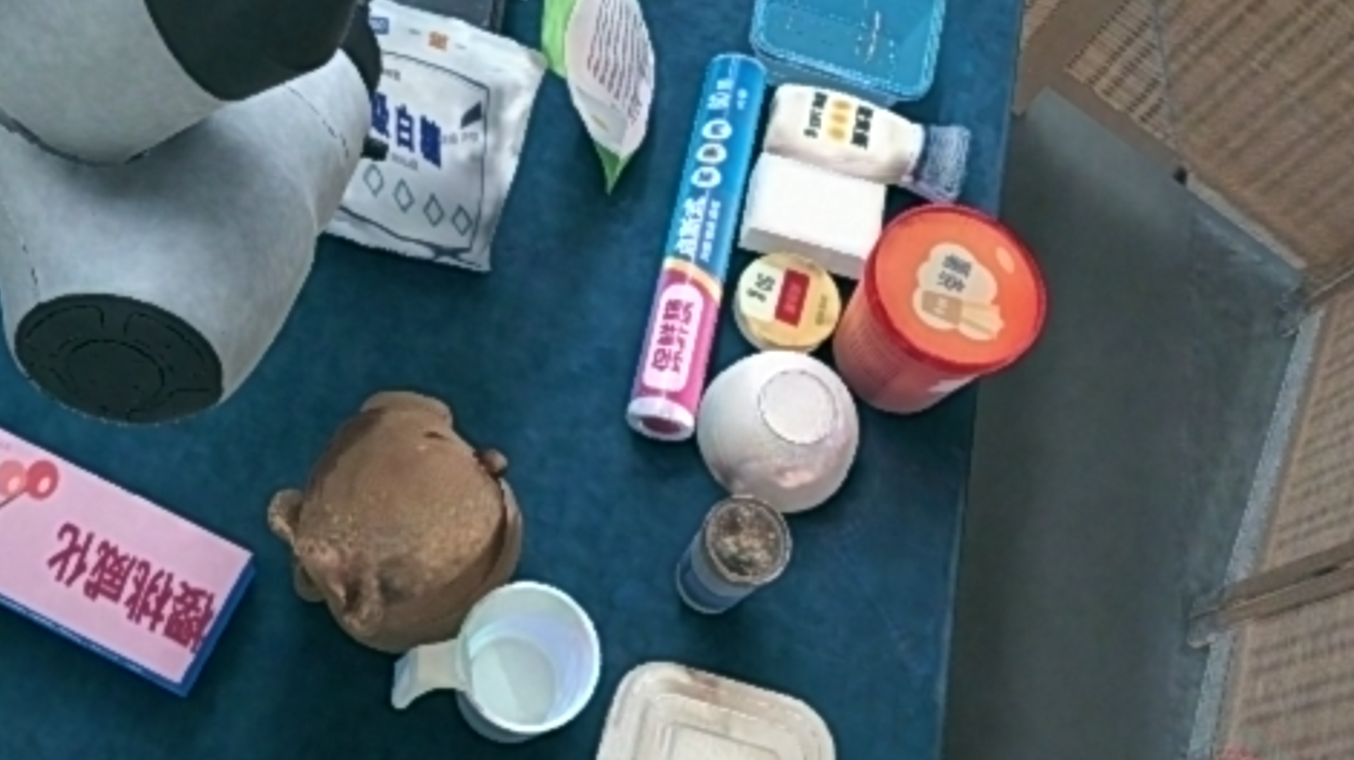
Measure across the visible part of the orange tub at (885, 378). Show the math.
True size ≈ 8.2 cm
Edge pixels: (841, 319), (935, 402)
Size in pixels = √((935 − 841)² + (402 − 319)²) = 125 px
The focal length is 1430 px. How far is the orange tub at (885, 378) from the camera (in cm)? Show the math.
Distance from the camera = focal length × true size ÷ size in pixels = 1430 × 8.2 ÷ 125 = 93.8 cm
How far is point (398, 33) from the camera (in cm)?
89.8
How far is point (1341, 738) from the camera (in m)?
1.40
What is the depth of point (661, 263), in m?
1.02
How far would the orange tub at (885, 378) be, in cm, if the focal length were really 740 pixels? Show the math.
Distance from the camera = focal length × true size ÷ size in pixels = 740 × 8.2 ÷ 125 = 48.5 cm
